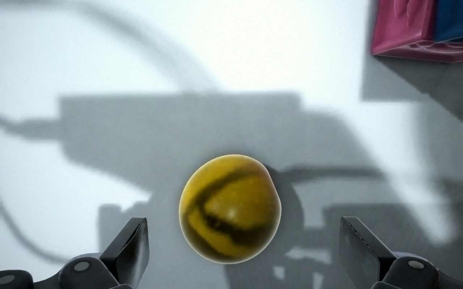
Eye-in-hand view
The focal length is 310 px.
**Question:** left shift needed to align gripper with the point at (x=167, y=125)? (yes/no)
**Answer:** Yes

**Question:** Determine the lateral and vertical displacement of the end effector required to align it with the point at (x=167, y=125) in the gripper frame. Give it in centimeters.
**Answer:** left 4.7, up 4.2

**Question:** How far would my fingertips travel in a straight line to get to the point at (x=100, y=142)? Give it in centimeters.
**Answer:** 11.0

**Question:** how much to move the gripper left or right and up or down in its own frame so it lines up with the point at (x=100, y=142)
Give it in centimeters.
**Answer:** left 9.0, up 3.1

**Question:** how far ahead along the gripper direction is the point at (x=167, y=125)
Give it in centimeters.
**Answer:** 5.6

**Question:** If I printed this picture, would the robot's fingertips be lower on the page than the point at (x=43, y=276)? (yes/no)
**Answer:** No

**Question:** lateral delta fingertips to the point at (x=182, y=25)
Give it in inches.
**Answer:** left 1.4

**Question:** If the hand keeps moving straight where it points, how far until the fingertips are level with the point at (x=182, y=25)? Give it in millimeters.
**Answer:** 56

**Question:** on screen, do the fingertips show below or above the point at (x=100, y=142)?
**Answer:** Below

